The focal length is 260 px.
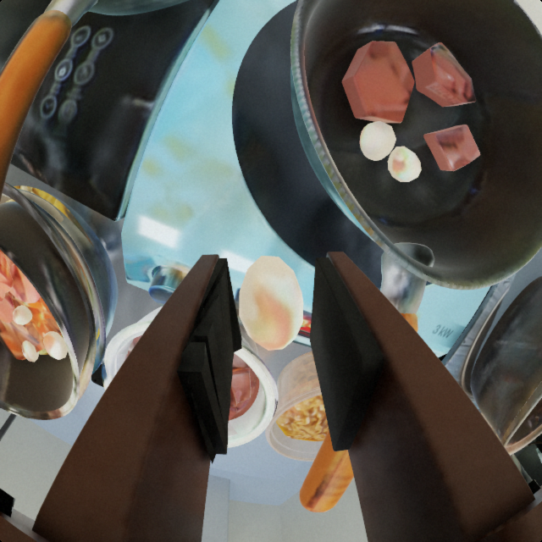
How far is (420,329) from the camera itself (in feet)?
0.698

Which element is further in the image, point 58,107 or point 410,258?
point 58,107

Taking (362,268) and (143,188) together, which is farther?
(362,268)

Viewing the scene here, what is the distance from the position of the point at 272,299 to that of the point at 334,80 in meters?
0.150

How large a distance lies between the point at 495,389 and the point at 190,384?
0.330 meters

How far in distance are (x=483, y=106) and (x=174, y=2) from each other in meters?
0.234

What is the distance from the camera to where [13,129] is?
0.211 feet

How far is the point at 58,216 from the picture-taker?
0.167 metres

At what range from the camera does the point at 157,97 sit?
0.138 metres

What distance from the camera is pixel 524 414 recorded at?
14.0cm

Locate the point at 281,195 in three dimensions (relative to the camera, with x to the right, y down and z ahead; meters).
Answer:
(0.007, -0.049, 0.164)

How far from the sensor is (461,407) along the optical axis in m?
0.020

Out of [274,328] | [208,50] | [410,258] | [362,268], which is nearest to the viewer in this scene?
[274,328]

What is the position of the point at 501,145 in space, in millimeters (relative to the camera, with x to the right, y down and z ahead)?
(177, -97, 130)

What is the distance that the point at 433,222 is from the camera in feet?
0.542

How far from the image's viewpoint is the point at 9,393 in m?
0.148

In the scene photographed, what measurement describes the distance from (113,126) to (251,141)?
0.330 feet
